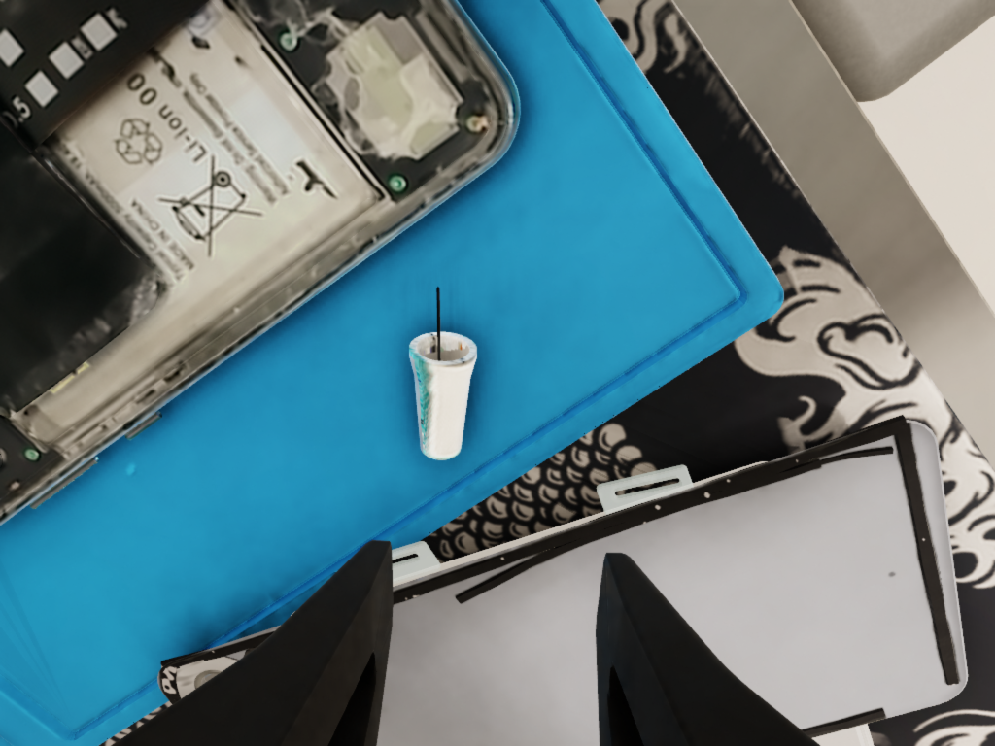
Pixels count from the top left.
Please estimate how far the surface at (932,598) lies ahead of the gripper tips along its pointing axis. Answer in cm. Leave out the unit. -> 3
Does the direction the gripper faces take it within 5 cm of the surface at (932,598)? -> no
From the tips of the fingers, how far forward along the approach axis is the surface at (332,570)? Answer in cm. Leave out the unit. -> 4
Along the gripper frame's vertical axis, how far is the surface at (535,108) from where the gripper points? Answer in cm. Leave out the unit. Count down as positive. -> -5
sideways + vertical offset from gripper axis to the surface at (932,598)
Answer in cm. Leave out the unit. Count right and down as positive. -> [8, 3]
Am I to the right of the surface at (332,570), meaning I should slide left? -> yes
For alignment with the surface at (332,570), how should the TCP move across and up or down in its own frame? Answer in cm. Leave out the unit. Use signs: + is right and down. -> [-4, 4]
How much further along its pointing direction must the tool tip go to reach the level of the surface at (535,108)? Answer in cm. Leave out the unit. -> 5
